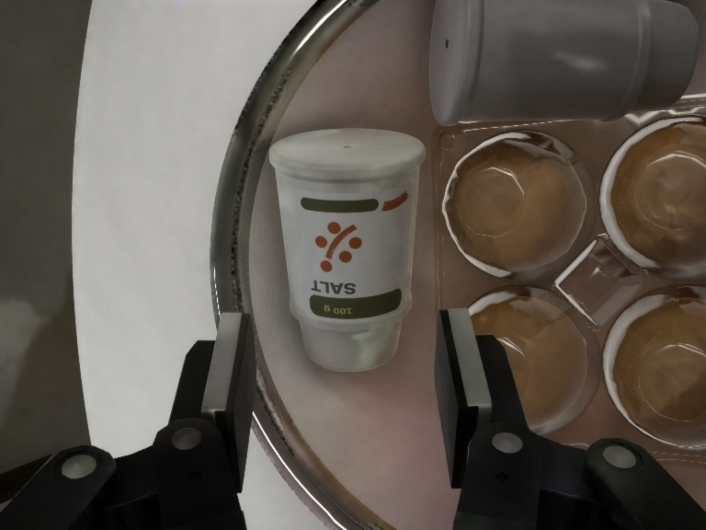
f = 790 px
How far is the salt shaker at (365, 221) from pixel (122, 245)? (Unit: mm) Answer: 155
What distance is there between pixel (221, 39) and pixel (302, 194)? (Unit: mm) Answer: 135
Is the salt shaker at (365, 221) or pixel (122, 245) the nearer one? Answer: salt shaker at (365, 221)
I wonder if pixel (221, 39) is further away from the camera than pixel (104, 489). Answer: yes
Figure out whether pixel (302, 194) or pixel (126, 170) is nearer the camera. Answer: pixel (302, 194)
